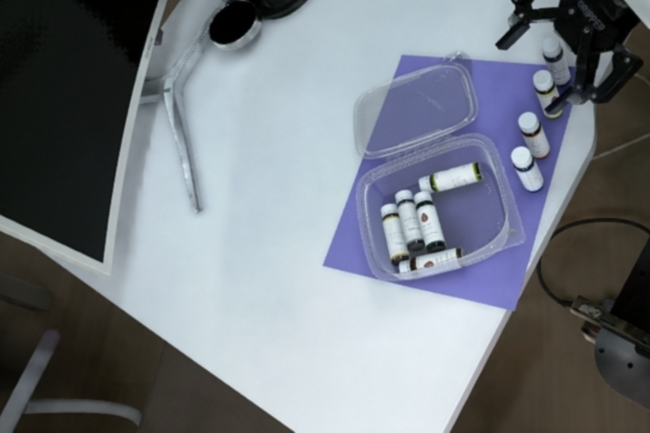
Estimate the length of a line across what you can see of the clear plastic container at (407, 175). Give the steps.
Actual span ~ 17.8 cm
Edge pixels: (355, 192), (495, 147)
Apparent span = sqrt((495 - 355)**2 + (192 - 147)**2) = 147 px
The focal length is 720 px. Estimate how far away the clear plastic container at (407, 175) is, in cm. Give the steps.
Distance = focal length * actual span / apparent span = 720 * 17.8 / 147 = 87.2 cm
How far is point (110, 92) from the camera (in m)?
1.014
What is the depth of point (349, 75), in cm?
106.5
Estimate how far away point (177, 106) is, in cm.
115.4
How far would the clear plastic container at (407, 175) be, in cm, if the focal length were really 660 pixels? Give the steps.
Distance = focal length * actual span / apparent span = 660 * 17.8 / 147 = 79.9 cm
